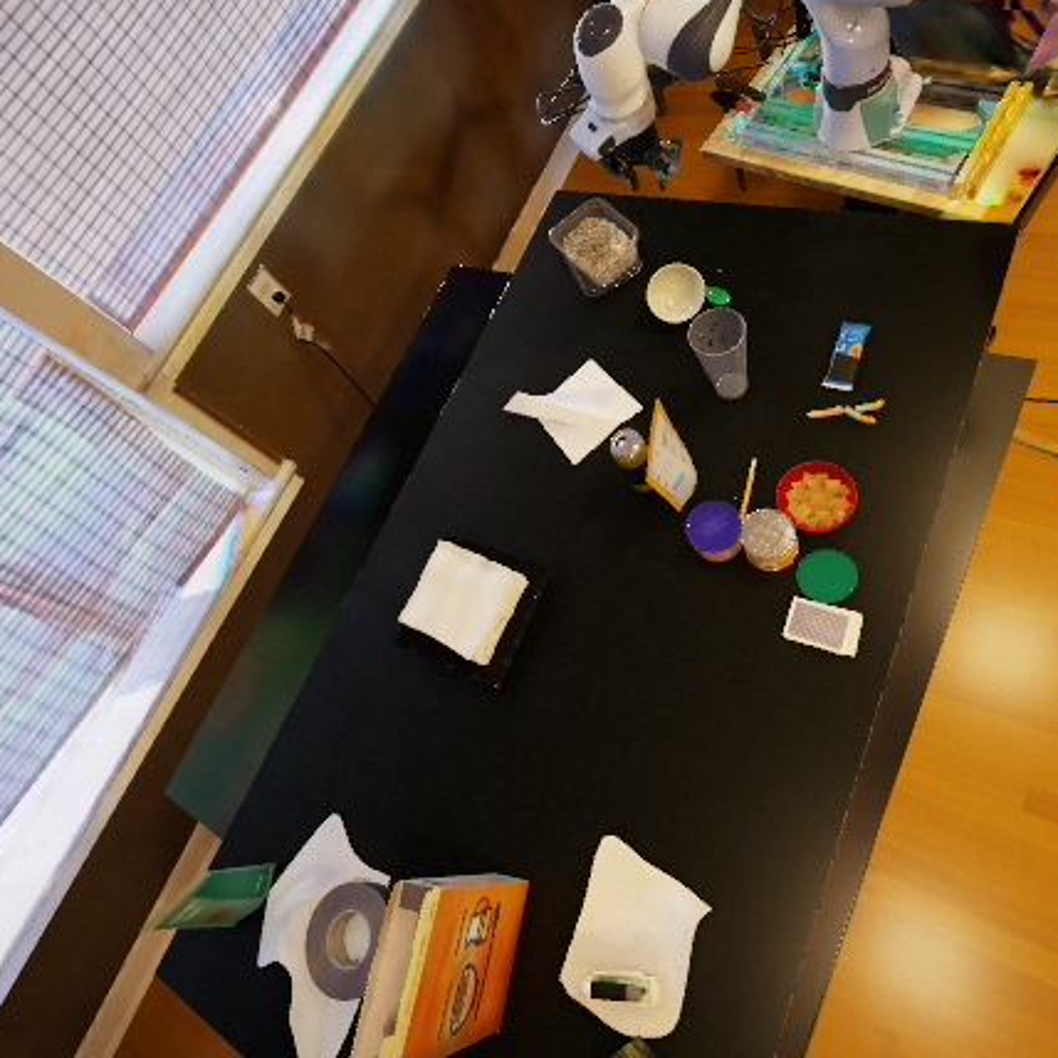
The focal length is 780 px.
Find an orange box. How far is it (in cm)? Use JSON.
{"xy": [470, 955], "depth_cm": 101.8}
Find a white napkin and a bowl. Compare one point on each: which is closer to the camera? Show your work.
White napkin: at (663, 925), depth ≈ 108.7 cm
Bowl: at (661, 290), depth ≈ 153.7 cm
Compare the depths: 108.7 < 153.7
Closer to the camera: white napkin
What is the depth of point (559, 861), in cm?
117.7
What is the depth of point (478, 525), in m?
1.493
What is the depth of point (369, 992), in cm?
90.3
